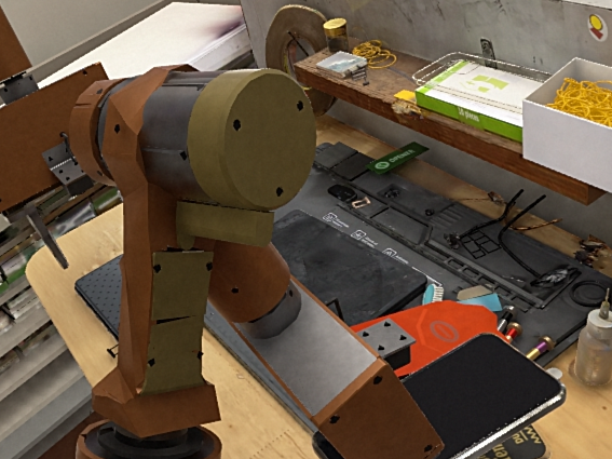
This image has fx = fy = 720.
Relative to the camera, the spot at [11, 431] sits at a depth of 64.6 inches.
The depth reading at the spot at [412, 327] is 26.0 inches.
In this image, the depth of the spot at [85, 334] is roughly 30.2 inches.
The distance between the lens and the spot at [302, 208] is 34.2 inches.
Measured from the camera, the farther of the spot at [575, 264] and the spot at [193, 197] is the spot at [575, 264].
